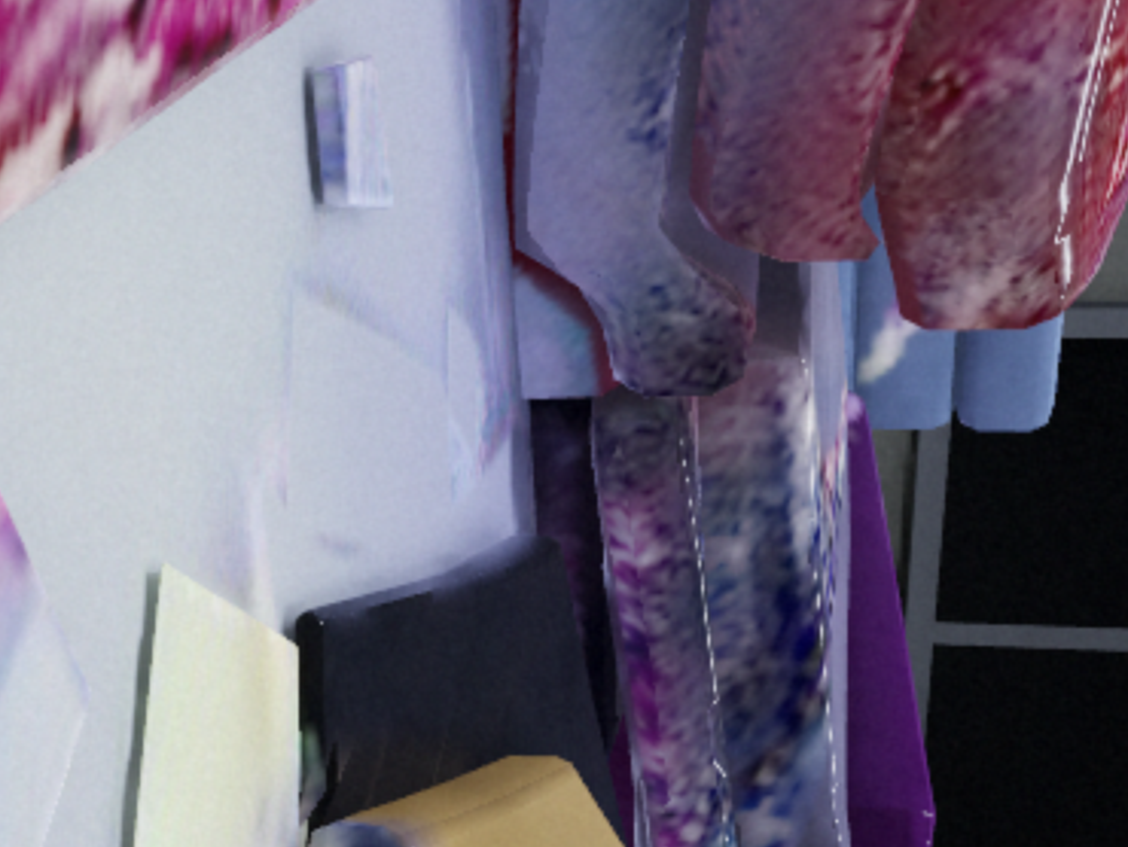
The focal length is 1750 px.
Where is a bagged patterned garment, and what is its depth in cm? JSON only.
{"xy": [678, 836], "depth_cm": 65.9}
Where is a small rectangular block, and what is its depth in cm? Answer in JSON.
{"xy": [358, 92], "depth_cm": 34.9}
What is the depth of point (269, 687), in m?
0.321
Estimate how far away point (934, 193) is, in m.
0.509
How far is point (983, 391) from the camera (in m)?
0.996
